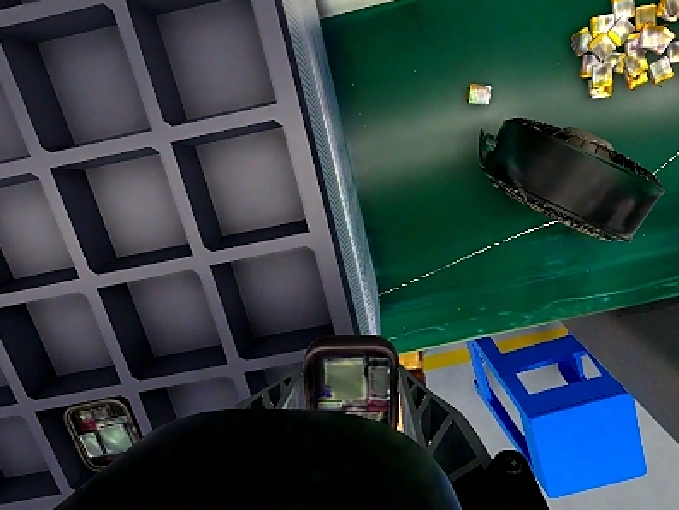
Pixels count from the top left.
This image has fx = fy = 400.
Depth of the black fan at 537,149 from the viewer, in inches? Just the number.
9.8
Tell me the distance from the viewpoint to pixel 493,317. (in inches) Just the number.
15.9
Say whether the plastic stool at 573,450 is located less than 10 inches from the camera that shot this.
no
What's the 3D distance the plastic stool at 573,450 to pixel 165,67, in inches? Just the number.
38.6
